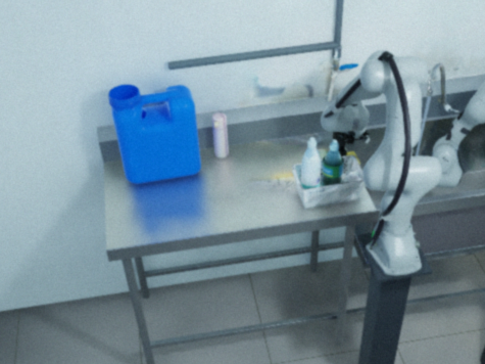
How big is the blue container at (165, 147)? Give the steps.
Real size ~ 36.9 cm
Edge pixels: (150, 94), (164, 179)
Apparent size = sqrt((164 - 150)**2 + (179 - 94)**2) = 86 px
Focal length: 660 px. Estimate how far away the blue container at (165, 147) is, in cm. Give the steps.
Distance = focal length * real size / apparent size = 660 * 36.9 / 86 = 283.2 cm
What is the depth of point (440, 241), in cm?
283.7
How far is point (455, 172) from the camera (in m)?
2.639
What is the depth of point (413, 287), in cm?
347.5
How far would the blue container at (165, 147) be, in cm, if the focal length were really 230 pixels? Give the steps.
Distance = focal length * real size / apparent size = 230 * 36.9 / 86 = 98.7 cm
